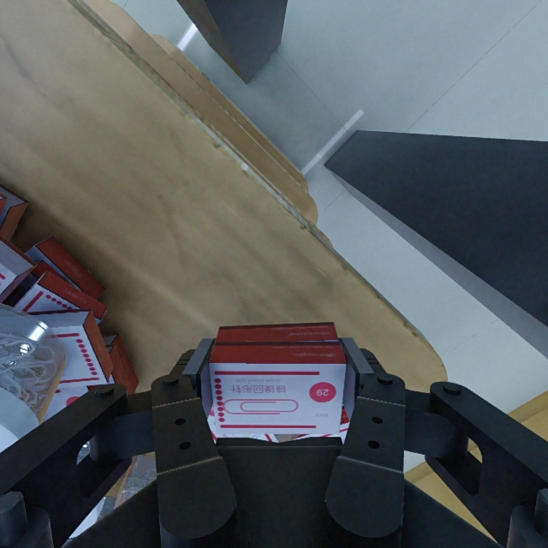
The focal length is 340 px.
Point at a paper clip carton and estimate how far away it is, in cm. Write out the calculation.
Location: (330, 335)
Opposite edges: (217, 331), (336, 331)
Apparent size = 336 - 217 = 119 px
Actual size ≈ 5.2 cm
Depth = focal length * actual size / apparent size = 340 * 5.2 / 119 = 14.9 cm
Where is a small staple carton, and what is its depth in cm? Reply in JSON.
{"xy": [49, 296], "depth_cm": 14.3}
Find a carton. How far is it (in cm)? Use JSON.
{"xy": [73, 330], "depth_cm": 13.9}
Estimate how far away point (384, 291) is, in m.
1.25
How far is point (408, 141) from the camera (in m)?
0.62
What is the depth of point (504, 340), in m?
1.34
